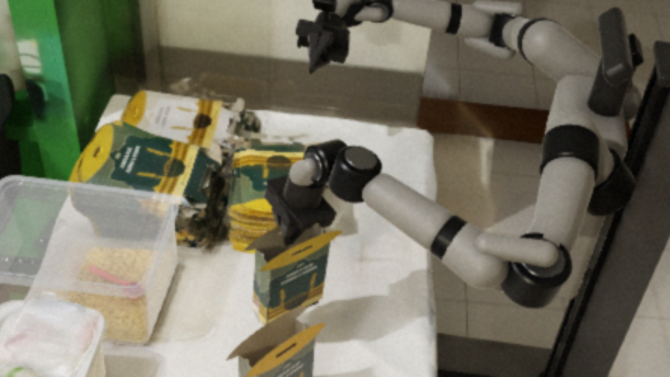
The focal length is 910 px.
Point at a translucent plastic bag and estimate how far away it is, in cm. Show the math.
Location: (46, 329)
Endpoints: (17, 319), (81, 357)
Apparent size = √((81 − 17)² + (357 − 319)²) = 74 px
Physical size ≈ 10.9 cm
Depth = focal length × physical size / apparent size = 910 × 10.9 / 74 = 134.0 cm
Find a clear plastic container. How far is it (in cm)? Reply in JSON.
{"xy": [91, 240], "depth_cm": 146.4}
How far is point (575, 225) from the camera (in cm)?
128.5
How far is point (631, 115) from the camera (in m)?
1.69
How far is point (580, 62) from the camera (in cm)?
164.2
